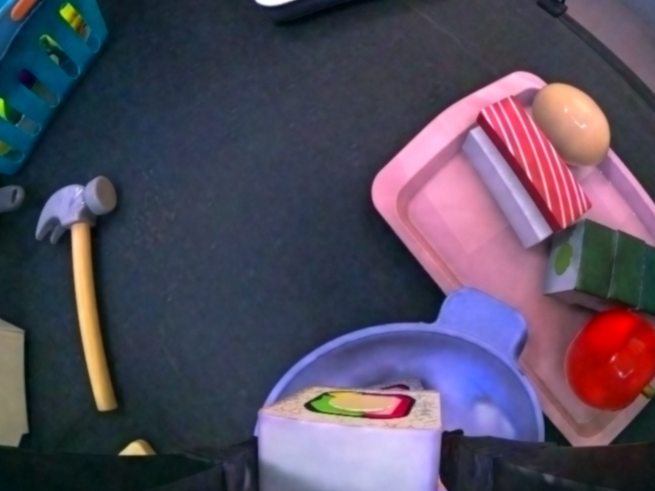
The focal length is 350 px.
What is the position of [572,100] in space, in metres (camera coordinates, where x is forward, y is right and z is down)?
(0.144, 0.134, -0.077)

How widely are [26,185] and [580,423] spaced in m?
0.47

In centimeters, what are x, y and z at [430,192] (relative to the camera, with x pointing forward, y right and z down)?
(18.9, 5.8, -3.0)

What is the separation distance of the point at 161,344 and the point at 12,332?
14.9 cm

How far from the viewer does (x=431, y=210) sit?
18.7 centimetres

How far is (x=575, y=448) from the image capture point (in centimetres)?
4.0

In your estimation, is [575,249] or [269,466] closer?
[269,466]

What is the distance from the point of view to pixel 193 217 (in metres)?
0.21

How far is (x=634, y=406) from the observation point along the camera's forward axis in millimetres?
134

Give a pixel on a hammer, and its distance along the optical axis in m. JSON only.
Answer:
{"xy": [82, 206], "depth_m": 0.198}

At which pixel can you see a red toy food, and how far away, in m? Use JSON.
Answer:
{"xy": [598, 371], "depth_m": 0.118}

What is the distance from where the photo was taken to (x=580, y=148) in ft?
0.49

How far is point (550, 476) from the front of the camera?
0.03 metres

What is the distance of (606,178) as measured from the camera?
0.17 meters

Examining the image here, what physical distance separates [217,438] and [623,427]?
0.24 metres

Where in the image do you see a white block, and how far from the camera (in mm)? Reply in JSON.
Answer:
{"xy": [298, 449], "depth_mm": 62}

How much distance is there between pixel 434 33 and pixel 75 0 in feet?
1.00

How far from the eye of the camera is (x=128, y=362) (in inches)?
7.70

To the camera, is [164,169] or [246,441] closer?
[246,441]

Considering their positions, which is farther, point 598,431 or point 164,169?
point 164,169
